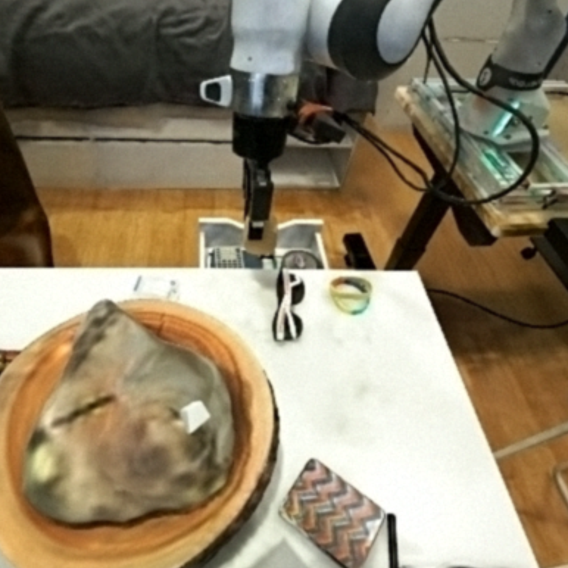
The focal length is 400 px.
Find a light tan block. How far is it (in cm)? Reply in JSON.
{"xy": [264, 246], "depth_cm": 63.1}
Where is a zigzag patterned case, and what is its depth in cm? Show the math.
Pixel: (311, 506)
Endpoints: (313, 544), (354, 488)
Apparent span = √((354 − 313)² + (544 − 488)²) = 69 px
Actual span ≈ 8.1 cm
Distance = focal length × actual span / apparent span = 400 × 8.1 / 69 = 47.0 cm
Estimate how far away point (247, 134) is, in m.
0.517
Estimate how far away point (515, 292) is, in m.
1.750
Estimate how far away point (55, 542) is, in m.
0.389
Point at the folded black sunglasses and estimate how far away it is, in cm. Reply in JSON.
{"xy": [287, 297], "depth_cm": 64.1}
